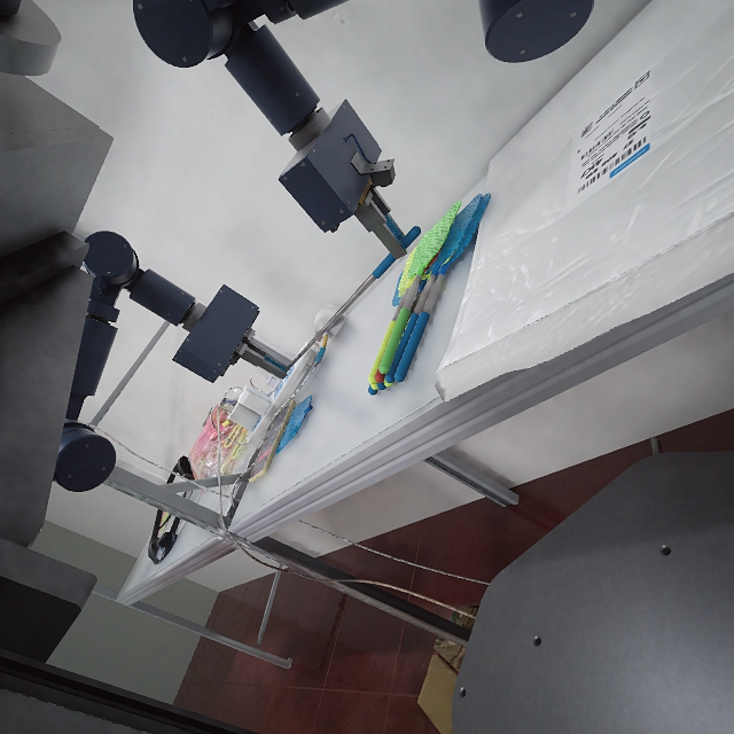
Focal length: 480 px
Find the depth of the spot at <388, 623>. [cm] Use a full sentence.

The depth of the spot at <388, 623> is 155 centimeters.

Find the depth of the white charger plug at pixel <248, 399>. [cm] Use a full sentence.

The depth of the white charger plug at pixel <248, 399> is 98 centimeters.

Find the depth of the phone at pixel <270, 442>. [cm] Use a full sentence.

The depth of the phone at pixel <270, 442> is 91 centimeters.

